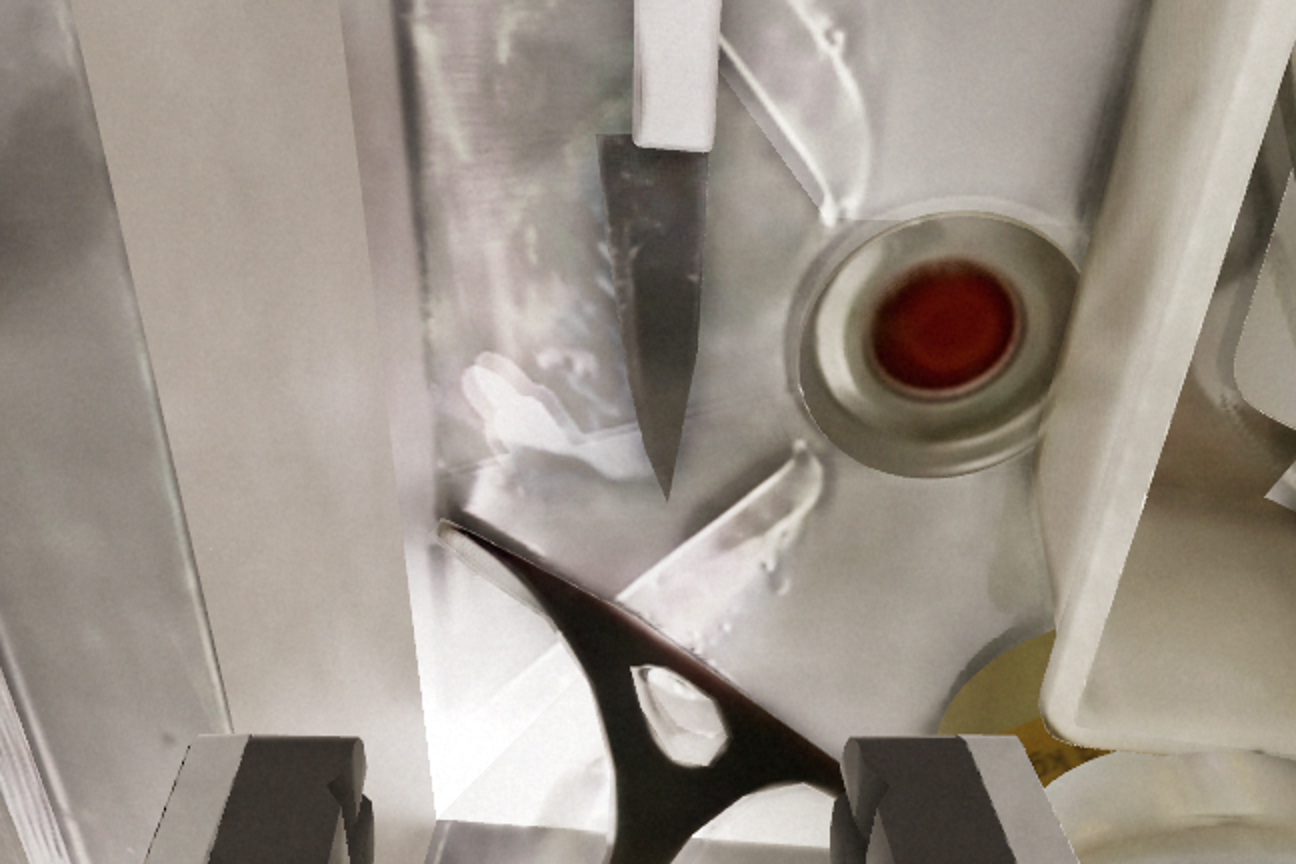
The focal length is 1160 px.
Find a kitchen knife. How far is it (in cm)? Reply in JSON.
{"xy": [653, 237], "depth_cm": 40.9}
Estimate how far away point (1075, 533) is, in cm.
38.8
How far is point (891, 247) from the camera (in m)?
0.422
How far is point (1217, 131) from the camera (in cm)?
27.1
